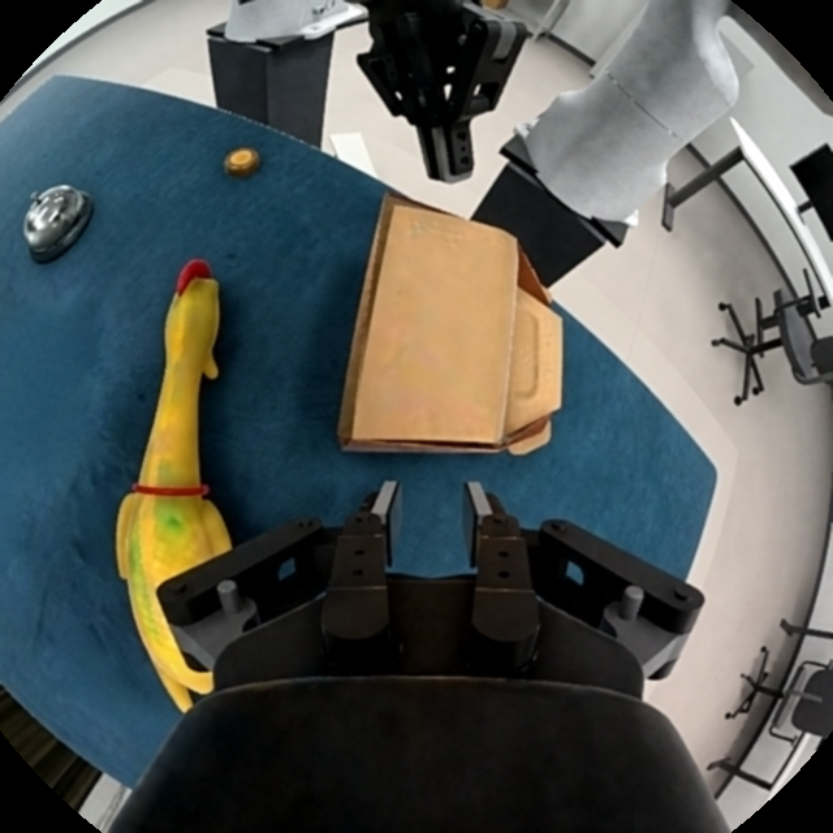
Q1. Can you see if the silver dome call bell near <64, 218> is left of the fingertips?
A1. yep

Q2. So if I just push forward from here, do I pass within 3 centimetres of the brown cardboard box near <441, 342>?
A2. nope

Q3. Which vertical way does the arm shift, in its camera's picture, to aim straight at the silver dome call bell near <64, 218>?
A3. up

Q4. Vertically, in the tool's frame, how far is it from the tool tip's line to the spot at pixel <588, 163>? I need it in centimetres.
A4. up: 26.7 centimetres

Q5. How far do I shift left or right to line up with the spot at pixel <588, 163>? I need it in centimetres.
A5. right: 15.6 centimetres

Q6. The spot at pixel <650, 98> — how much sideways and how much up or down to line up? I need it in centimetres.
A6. right: 18.7 centimetres, then up: 30.1 centimetres

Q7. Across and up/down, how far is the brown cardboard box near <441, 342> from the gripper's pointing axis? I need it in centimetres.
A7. right: 0.4 centimetres, then up: 7.0 centimetres

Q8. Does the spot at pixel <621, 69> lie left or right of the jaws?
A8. right

